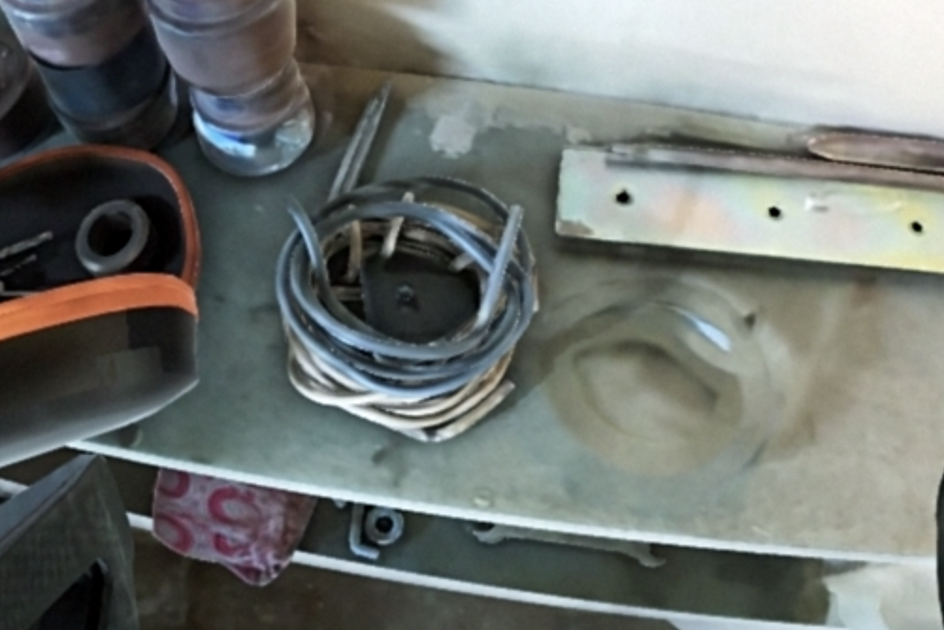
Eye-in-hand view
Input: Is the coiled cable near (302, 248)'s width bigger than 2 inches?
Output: yes
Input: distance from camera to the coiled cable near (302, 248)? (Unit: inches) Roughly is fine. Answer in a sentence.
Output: The camera is 13 inches from the coiled cable near (302, 248).
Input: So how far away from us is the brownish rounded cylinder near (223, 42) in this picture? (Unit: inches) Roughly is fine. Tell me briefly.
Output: Roughly 12 inches from the viewpoint.
